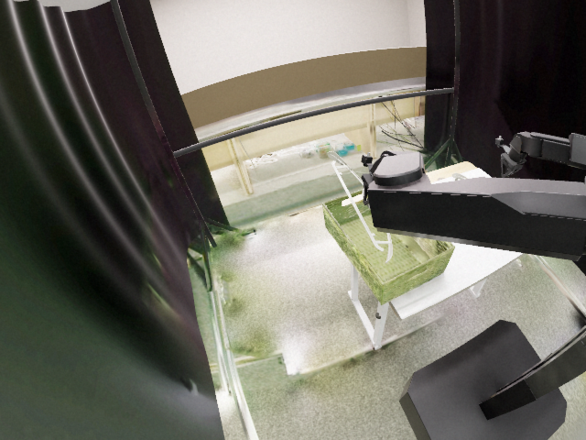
Q: Please estimate how far the spot at 443,233 lies from the spot at 398,181. (Unit: inches) A rough figure will do. Tell me briefly.
A: I get 4 inches.
Q: Please estimate how far the spot at 451,402 lies from the spot at 486,380. (Unit: inches) A rough figure will do. Tell me briefly.
A: I get 7 inches.
Q: Please estimate how far the spot at 536,394 lies from the spot at 542,192. (Unit: inches) A rough figure will do. Tell me briefly.
A: I get 26 inches.
Q: Which has the larger depth value, the spot at 451,402 or the spot at 443,233? Tell me briefly.
A: The spot at 451,402, it's more distant.
Q: So how far away from us is the spot at 470,207 in this picture (inches)? A rough figure will do. Tell me briefly.
A: About 11 inches from the camera.
Q: is the spot at 542,192 behind the spot at 536,394 depth-wise
A: no
